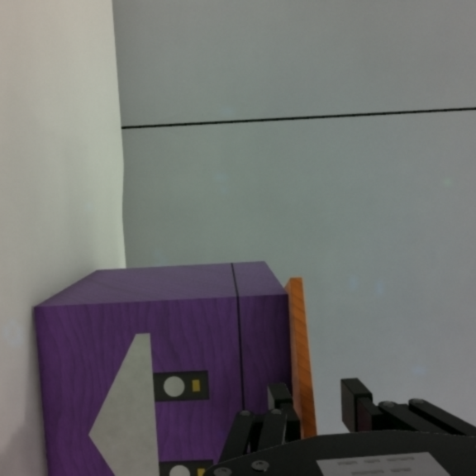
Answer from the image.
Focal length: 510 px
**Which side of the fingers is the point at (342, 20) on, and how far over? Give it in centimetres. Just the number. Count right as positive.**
+8.7

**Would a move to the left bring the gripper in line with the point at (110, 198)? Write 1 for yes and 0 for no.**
1

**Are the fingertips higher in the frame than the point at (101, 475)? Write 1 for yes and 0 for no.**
1

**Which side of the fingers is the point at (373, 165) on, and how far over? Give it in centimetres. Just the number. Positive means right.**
+11.9

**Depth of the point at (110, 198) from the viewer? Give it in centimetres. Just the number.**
38.9

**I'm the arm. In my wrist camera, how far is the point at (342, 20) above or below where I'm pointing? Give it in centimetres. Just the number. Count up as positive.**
+23.4

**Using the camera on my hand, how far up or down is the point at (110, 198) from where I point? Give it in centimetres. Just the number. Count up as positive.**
+7.9

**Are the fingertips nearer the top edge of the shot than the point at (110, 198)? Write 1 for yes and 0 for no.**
0

